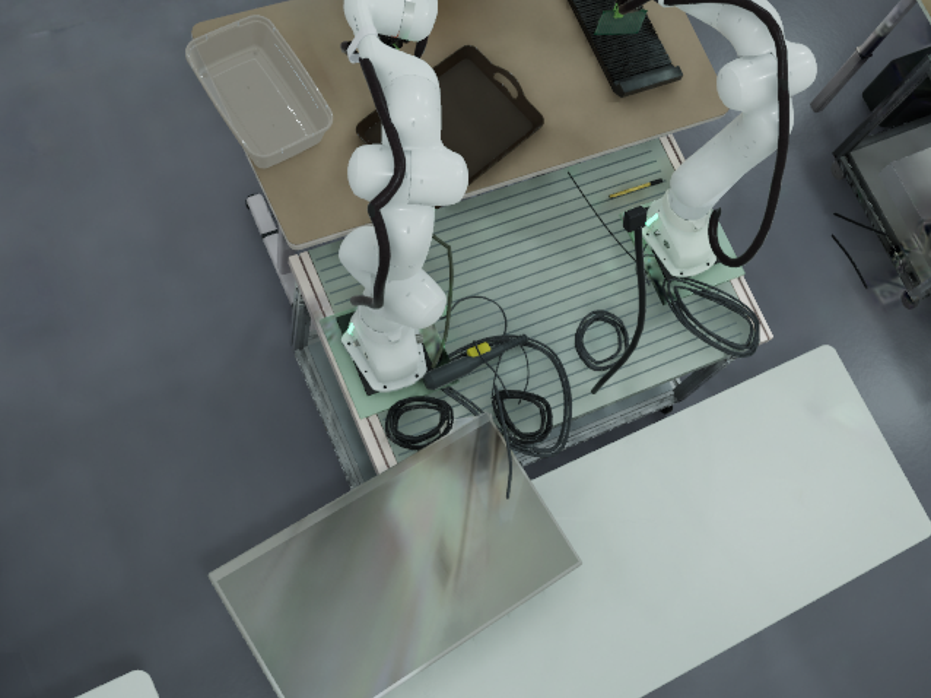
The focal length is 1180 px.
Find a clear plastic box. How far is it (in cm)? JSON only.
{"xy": [240, 50], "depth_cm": 278.7}
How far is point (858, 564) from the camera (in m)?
2.953
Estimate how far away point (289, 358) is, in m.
3.562
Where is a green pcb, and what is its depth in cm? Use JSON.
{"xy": [606, 28], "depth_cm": 292.2}
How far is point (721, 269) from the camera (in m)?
3.066
